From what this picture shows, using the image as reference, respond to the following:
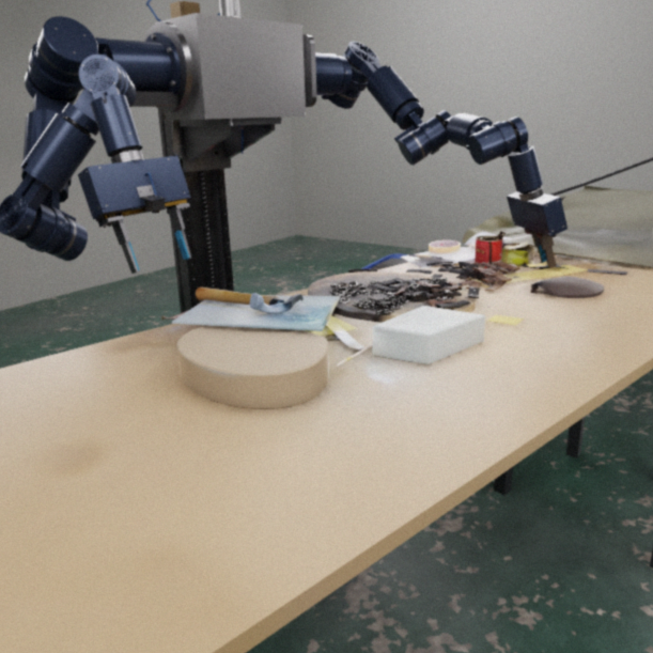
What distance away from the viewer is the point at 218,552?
53.1 cm

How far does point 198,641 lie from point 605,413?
209.0 centimetres

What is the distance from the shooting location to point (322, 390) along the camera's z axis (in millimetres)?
828

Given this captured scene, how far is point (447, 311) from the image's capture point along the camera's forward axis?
3.270 feet

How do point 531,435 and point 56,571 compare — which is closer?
point 56,571

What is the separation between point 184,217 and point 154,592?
1213 mm

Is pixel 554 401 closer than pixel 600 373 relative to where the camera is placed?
Yes

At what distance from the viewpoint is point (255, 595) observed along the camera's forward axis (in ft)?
1.577

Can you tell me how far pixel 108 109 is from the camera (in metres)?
0.945

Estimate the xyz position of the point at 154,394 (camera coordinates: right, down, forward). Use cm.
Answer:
(-24.0, 9.5, 84.0)

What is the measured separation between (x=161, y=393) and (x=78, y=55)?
0.648 m

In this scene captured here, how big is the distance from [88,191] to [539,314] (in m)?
0.812

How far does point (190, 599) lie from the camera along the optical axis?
480mm

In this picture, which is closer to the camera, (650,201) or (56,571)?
(56,571)

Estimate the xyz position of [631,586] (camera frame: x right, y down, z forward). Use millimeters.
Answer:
(711, 607, 1404)

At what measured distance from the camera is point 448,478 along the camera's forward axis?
627 mm

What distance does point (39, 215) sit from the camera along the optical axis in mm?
1023
